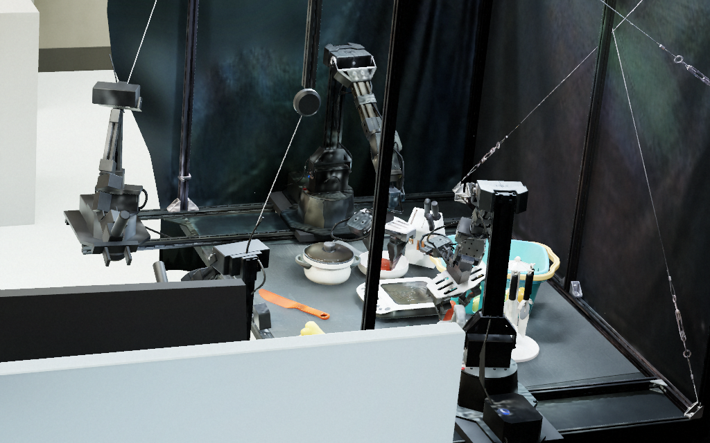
What depth does the camera see the point at (680, 126) at?
1. 4.8 ft
2. 12.8 ft
3. 7.8 ft
2. 12.8 ft
Measure the point at (263, 189) to the toy knife seen at (291, 304), straight line.
1. 3.6 ft
2. 1.9 ft
2. 1.9 ft
From where this photo was taken, how far away is the point at (502, 143)?
1. 22.5 ft
2. 15.4 ft
2. 15.4 ft
I'd like the distance from the camera to the toy knife seen at (291, 304).
1. 19.8 ft
2. 28.3 ft
3. 9.7 ft
4. 13.8 ft
4. 13.8 ft
What's the z-distance of the toy kitchen utensil seen at (513, 297) from the camera?
1. 88.1 ft
2. 24.9 ft
3. 46.8 ft
4. 13.2 ft
4. 13.2 ft
What depth does the camera see the point at (358, 219) at?
1. 23.3 ft
2. 64.6 ft
3. 14.0 ft
4. 38.8 ft
3. 14.0 ft
